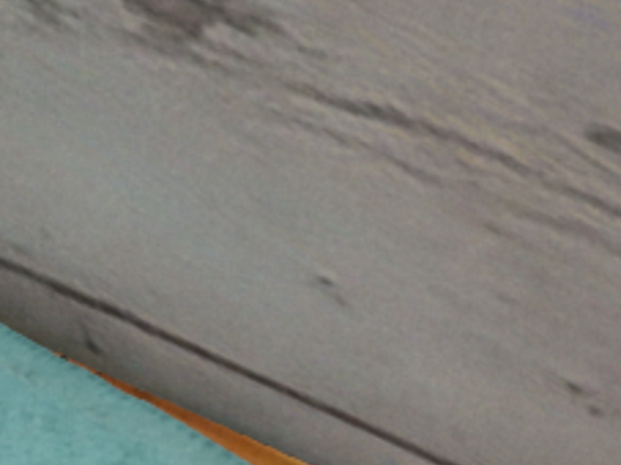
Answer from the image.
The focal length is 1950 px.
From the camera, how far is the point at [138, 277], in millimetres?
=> 270 millimetres
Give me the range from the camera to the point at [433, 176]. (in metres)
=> 0.227 metres
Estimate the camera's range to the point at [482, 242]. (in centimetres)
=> 22.8 centimetres
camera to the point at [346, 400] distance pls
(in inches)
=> 10.2 inches
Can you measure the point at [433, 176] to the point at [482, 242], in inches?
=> 0.4 inches
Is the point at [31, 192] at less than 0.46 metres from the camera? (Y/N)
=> Y
